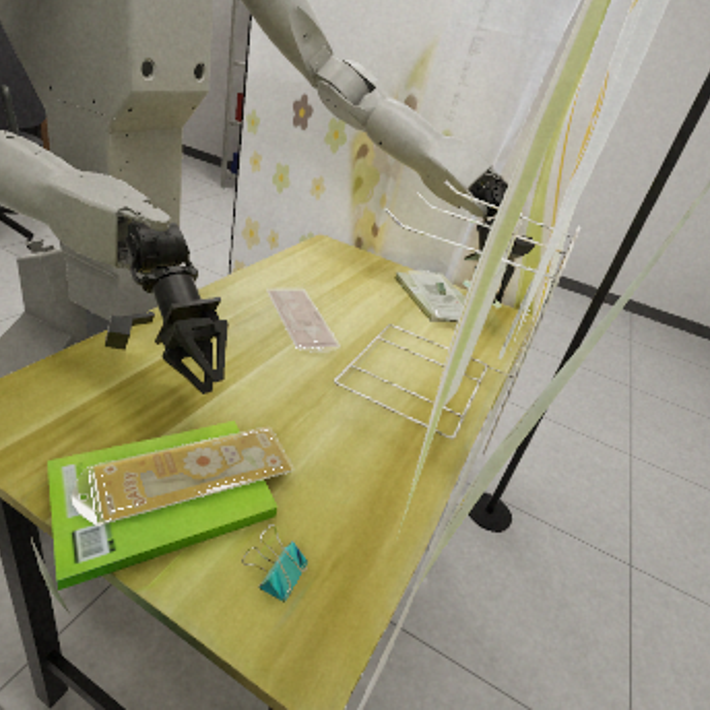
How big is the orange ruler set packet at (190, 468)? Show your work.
Real span ≈ 24.0 cm
Edge pixels: (72, 502), (280, 443)
Apparent span = √((280 − 72)² + (502 − 443)²) = 216 px
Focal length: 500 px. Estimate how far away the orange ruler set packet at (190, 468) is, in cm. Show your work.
Distance from the camera = focal length × real span / apparent span = 500 × 24.0 / 216 = 55.6 cm
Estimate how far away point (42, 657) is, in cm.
90.1
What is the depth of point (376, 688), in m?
1.136
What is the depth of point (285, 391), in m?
0.788
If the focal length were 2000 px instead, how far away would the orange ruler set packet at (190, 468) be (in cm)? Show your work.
Distance from the camera = focal length × real span / apparent span = 2000 × 24.0 / 216 = 222.2 cm
